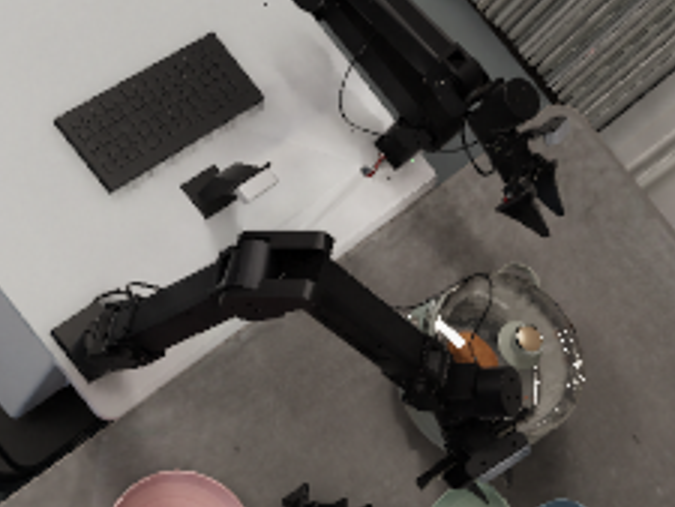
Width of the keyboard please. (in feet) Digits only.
0.4
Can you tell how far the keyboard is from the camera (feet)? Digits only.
7.0
